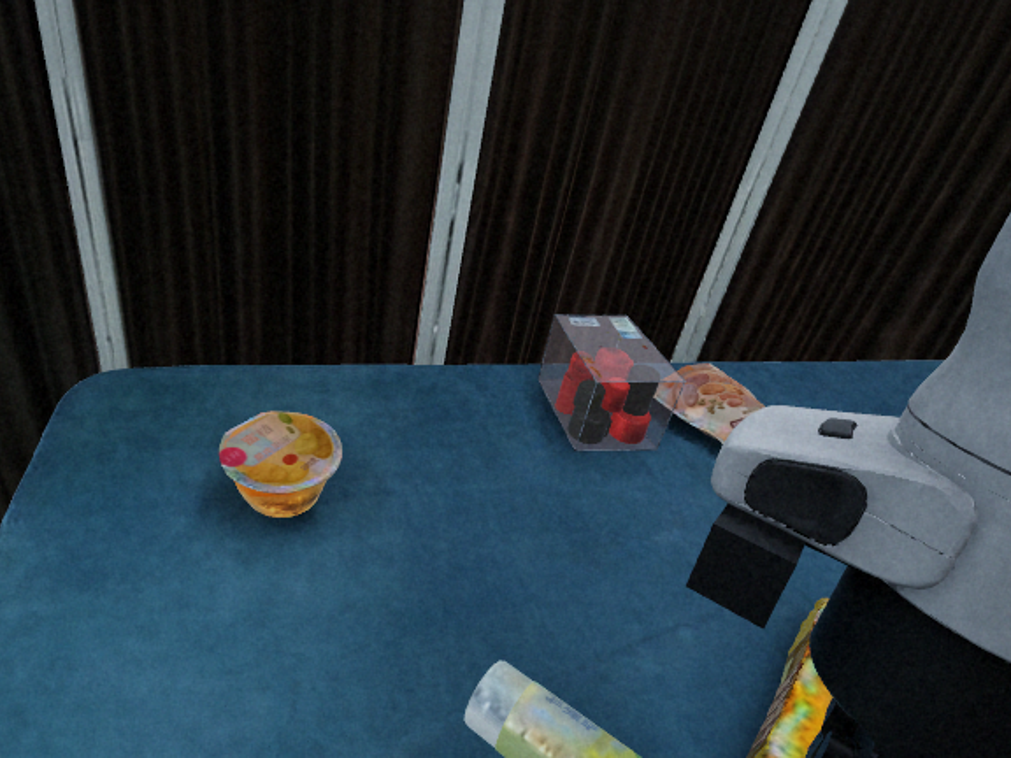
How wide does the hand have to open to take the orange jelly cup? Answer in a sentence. The span of the orange jelly cup from edge to edge is 8.5 centimeters.
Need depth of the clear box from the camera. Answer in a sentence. The camera sees the clear box at a depth of 60.7 centimeters.
